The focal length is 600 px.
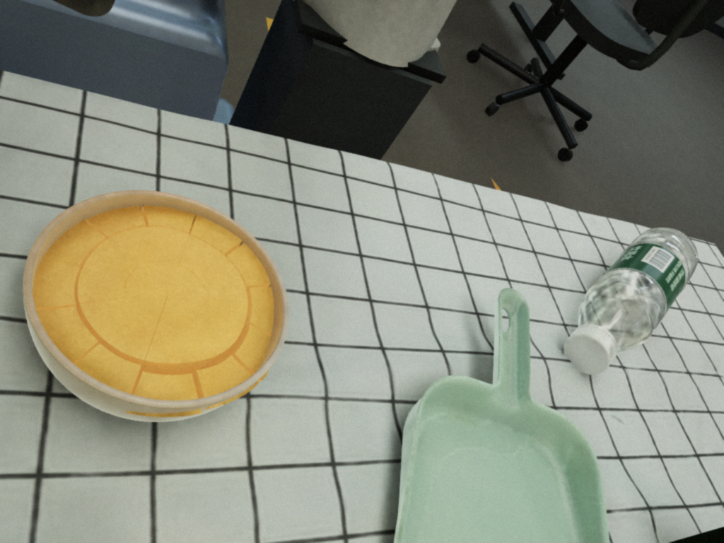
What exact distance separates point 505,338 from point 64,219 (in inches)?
11.00

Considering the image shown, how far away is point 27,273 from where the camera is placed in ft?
0.806

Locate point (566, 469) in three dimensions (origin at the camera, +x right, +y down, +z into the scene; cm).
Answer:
(13.4, 13.0, 39.5)

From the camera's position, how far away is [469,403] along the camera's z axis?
38.3 centimetres

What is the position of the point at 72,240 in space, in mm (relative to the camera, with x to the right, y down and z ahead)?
(-132, -14, 275)

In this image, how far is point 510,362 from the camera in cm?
40.3

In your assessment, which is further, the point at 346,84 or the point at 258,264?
the point at 346,84

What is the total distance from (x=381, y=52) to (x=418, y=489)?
429 mm

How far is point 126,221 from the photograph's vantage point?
0.293 m

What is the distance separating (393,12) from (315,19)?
0.248 feet

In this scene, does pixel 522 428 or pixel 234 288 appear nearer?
pixel 234 288

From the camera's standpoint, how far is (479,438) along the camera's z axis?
1.248 feet

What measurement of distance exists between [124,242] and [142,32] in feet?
1.152

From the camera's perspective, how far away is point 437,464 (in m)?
0.353

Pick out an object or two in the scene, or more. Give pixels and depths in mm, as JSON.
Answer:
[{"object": "green dustpan", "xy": [536, 474], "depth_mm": 385}, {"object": "clear bottle", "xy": [656, 260], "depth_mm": 525}]

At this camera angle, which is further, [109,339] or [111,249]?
[111,249]

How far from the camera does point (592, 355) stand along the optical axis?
45.4 centimetres

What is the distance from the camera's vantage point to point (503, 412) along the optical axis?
389 mm
